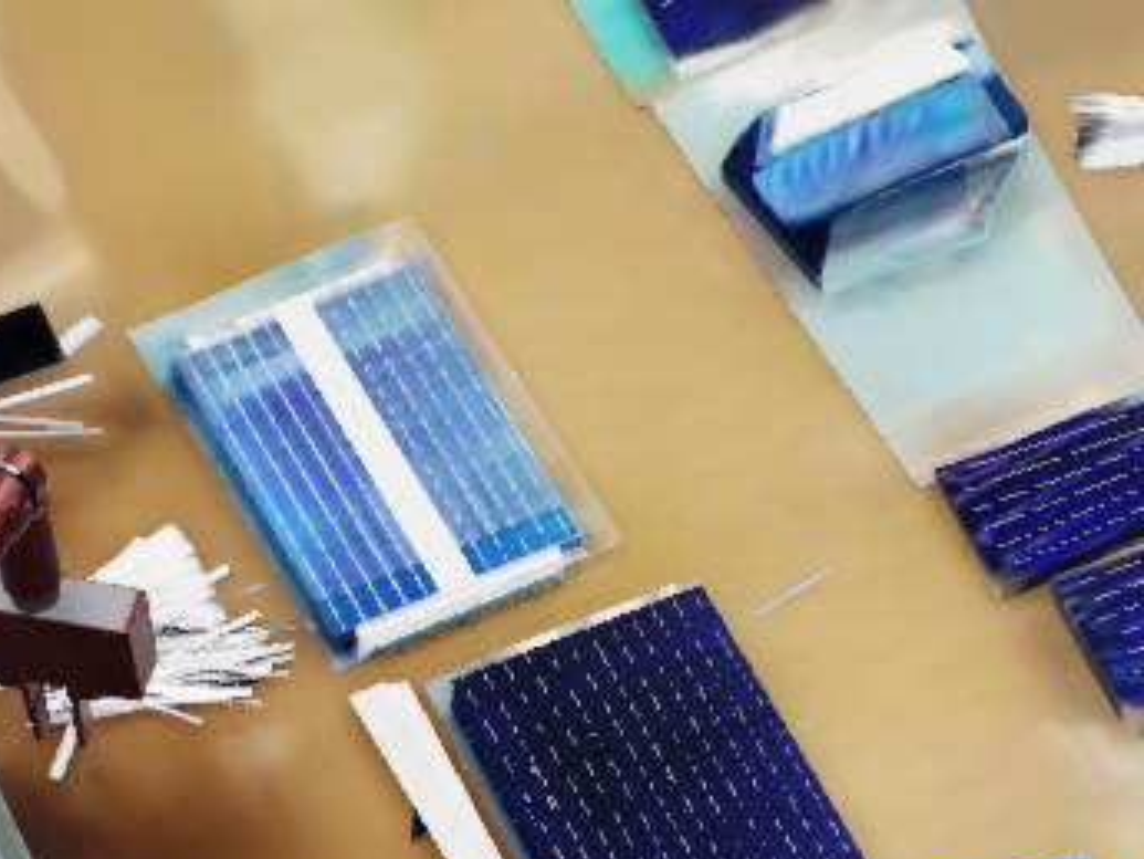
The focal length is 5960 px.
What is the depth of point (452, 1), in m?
4.994
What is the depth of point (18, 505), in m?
4.284
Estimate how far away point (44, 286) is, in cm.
486.9
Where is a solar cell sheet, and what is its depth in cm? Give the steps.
Position in the image: (605, 674)
Edges: (543, 851), (781, 719)
Apparent span = √((781 - 543)² + (851 - 719)²) = 272 px
Physical span ≈ 21.2 cm
Distance from the camera = focal length × physical span / apparent span = 5960 × 21.2 / 272 = 464.5 cm
